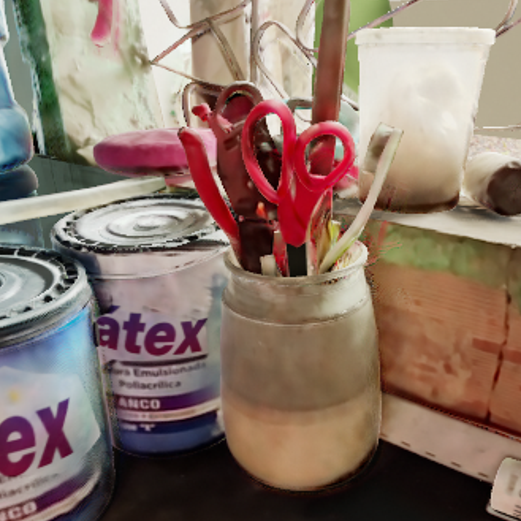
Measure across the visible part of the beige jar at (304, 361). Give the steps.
True span ~ 12.5 cm
Opposite edges: (220, 361), (380, 361)
Apparent span = 380 - 220 = 160 px
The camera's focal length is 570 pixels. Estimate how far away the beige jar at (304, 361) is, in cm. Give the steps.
Distance = focal length * true span / apparent span = 570 * 12.5 / 160 = 44.5 cm
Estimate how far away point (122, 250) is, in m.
0.443
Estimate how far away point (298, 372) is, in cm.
41.2
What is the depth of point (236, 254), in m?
0.426
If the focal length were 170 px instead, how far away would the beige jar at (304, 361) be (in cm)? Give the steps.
Distance = focal length * true span / apparent span = 170 * 12.5 / 160 = 13.3 cm
